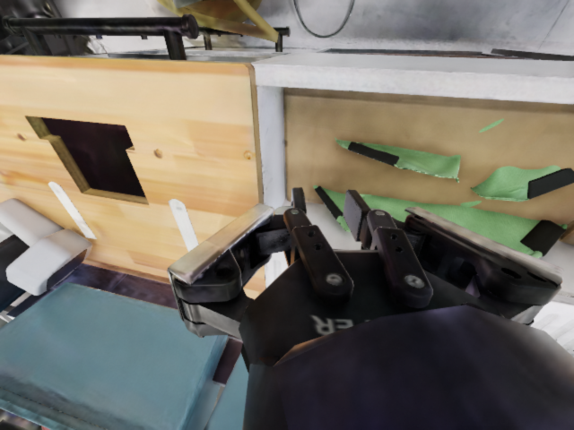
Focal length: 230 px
viewer distance to the light gray block at (46, 249): 10.9 inches
camera depth of point (322, 79): 5.9 inches
point (484, 279) depth value: 3.4 inches
depth of point (422, 97): 8.1 inches
farther item, point (439, 424) vs point (291, 330): point (291, 330)
farther-by point (191, 219) vs point (503, 74): 4.7 inches
point (291, 330)–the light gray block at (46, 249) distance: 14.2 inches
Euclidean point (503, 74)–point (422, 97): 3.2 inches
